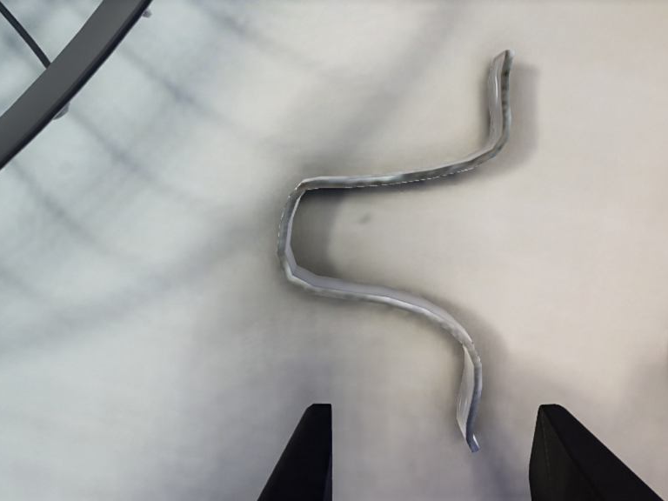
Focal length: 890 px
Query: If I drew a straight line from the bent metal bracket seen at [468, 405] to the spot at [478, 291], how long would it be, in cm?
Result: 2.5 cm.
Query: If I drew a straight line from the spot at [408, 364] to the spot at [484, 416], how long would it be, in cm?
Result: 2.0 cm.
Query: If I drew a straight line from the spot at [490, 239] to the spot at [206, 74], how long would it be, in cm?
Result: 6.6 cm.
Query: If I drew a straight line from the spot at [535, 228] to the spot at [228, 128], how long would it be, in cm?
Result: 6.5 cm.
Query: Depth estimate for the bent metal bracket seen at [468, 405], please. (in cm)
Result: 17.0 cm.
Query: Is the spot at [228, 128] less than 10 cm away from where the picture was taken?
Result: No.
Query: Distance from camera to the spot at [490, 239]: does it exceed 8 cm?
Result: Yes.
Query: Quick one: depth of the spot at [478, 291], in cm?
Result: 18.2 cm.
